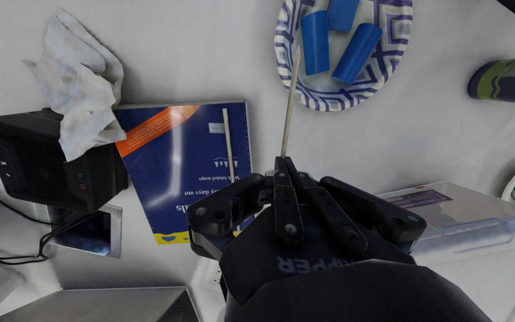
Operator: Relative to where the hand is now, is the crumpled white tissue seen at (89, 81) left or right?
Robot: left
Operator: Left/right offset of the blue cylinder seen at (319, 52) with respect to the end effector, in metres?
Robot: right 0.049 m
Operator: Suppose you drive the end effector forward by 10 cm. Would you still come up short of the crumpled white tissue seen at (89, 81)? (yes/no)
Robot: no
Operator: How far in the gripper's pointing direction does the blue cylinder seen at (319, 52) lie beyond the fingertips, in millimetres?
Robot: 76 mm
